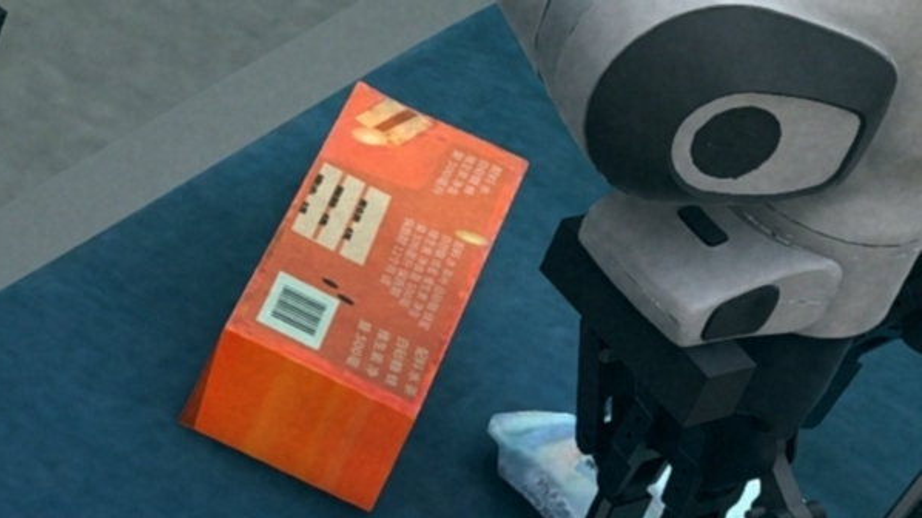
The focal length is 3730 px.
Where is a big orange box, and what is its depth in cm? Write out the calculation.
Location: (413, 188)
Opposite edges: (266, 250), (450, 338)
Apparent size = √((450 - 266)² + (338 - 250)²) = 204 px
Actual size ≈ 8.6 cm
Depth = focal length × actual size / apparent size = 3730 × 8.6 / 204 = 157.2 cm
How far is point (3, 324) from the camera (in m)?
1.566
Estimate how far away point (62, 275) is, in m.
1.607
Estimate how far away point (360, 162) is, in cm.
165.6
